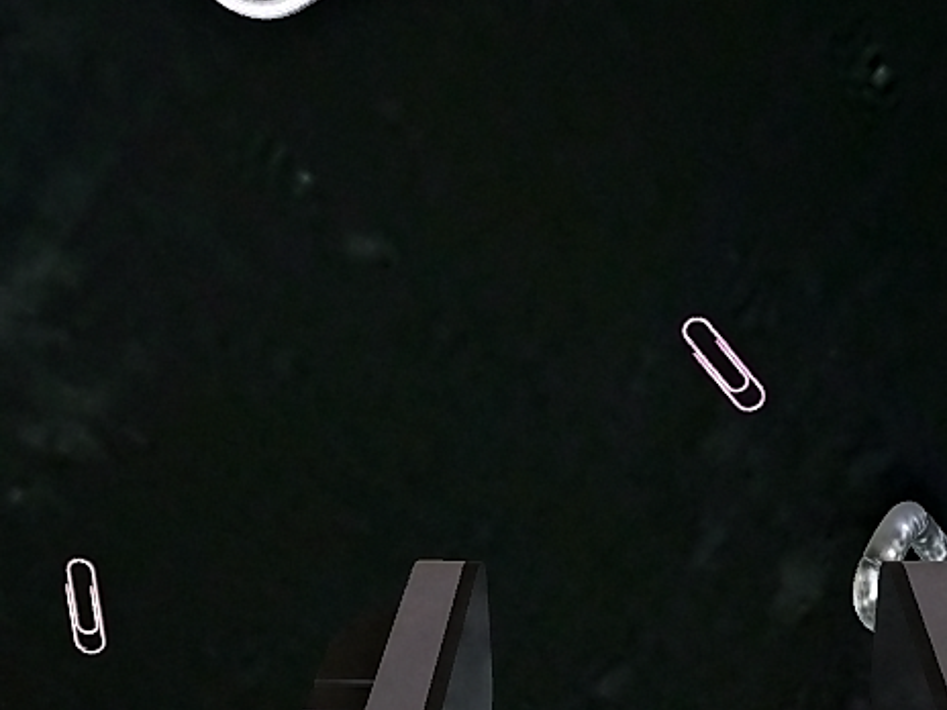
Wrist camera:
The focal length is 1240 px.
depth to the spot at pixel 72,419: 28.9 cm.
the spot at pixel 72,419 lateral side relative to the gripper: Left.
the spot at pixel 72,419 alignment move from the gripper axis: 13.9 cm to the left and 5.3 cm down.
